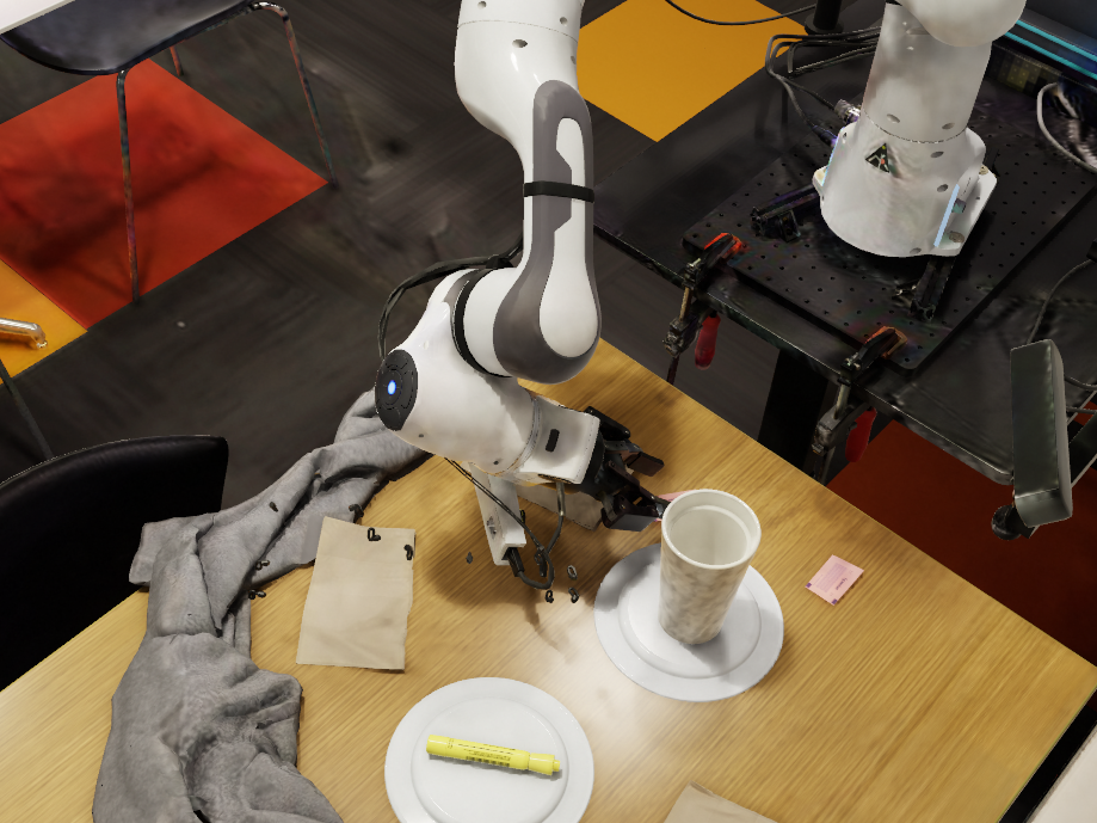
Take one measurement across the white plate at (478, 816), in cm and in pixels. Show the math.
Actual size ≈ 18.9 cm
Edges: (384, 772), (594, 772)
Apparent size = 594 − 384 = 210 px
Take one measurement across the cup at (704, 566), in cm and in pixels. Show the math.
Actual size ≈ 8.2 cm
Edges: (660, 564), (747, 568)
Apparent size = √((747 − 660)² + (568 − 564)²) = 87 px
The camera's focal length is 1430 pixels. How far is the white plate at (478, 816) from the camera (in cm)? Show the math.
Depth = focal length × actual size ÷ apparent size = 1430 × 18.9 ÷ 210 = 128.7 cm
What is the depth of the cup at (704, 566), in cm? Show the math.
Depth = focal length × actual size ÷ apparent size = 1430 × 8.2 ÷ 87 = 134.8 cm
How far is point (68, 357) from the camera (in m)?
2.625
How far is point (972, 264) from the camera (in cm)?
160.7
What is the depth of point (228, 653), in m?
1.315
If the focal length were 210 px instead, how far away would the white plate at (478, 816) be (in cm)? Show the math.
Depth = focal length × actual size ÷ apparent size = 210 × 18.9 ÷ 210 = 18.9 cm
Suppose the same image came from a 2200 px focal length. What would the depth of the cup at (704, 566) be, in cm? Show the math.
Depth = focal length × actual size ÷ apparent size = 2200 × 8.2 ÷ 87 = 207.4 cm
